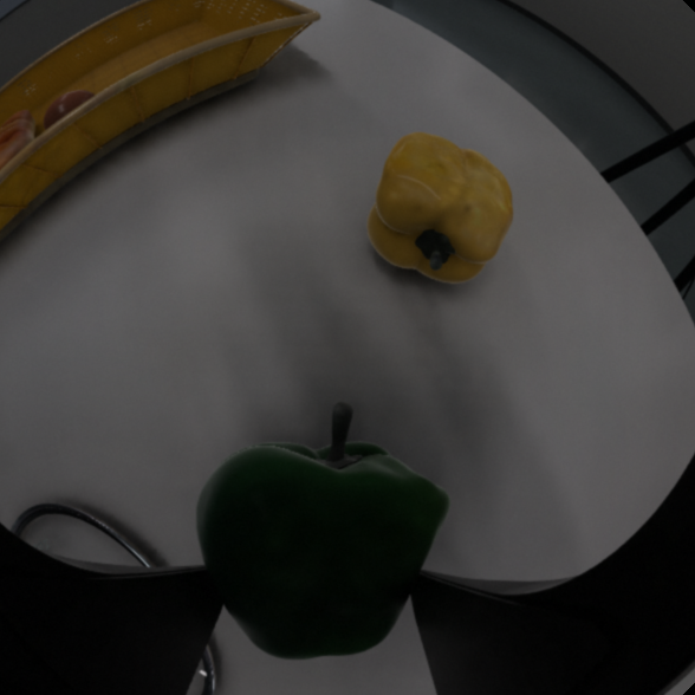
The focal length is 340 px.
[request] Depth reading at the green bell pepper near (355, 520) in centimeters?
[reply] Maybe 7.6 centimetres.
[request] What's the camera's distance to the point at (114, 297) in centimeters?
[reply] 17.6 centimetres or so.
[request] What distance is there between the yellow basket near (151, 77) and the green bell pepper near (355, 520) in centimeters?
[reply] Around 28.7 centimetres.
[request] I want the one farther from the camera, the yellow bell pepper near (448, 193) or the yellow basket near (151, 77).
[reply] The more distant is the yellow basket.
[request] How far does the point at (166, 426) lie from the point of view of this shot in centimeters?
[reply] Roughly 15.8 centimetres from the viewpoint.
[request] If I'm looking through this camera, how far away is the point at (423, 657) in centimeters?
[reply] The depth is 12.9 centimetres.
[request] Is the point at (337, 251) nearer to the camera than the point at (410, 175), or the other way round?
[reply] I'd say the point at (410, 175).
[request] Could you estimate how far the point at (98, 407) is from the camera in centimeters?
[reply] Roughly 15.8 centimetres.
